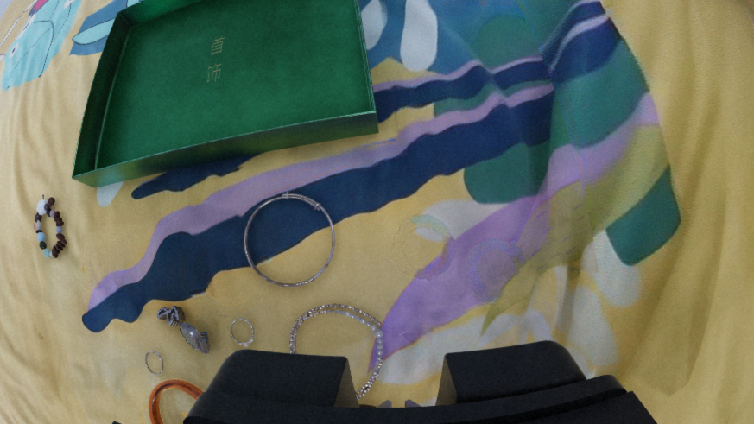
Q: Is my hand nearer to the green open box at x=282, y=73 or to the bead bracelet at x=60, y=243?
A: green open box
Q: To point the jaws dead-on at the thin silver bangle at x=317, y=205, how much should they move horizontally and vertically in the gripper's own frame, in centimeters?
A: 5.6 to the left, 6.5 up
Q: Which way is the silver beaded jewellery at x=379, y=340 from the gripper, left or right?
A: left
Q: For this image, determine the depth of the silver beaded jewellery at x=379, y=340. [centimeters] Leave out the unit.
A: 20.7
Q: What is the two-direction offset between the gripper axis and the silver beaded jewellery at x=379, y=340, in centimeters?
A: 1.1 to the left, 1.8 down
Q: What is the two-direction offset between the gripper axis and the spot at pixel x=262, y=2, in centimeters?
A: 13.8 to the left, 25.4 up
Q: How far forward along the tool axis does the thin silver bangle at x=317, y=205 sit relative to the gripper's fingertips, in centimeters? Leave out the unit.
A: 11.8
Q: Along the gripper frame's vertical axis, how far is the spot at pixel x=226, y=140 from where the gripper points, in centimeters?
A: 11.3 up
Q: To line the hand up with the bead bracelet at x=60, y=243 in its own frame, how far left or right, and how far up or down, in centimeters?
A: 34.4 to the left, 1.9 up
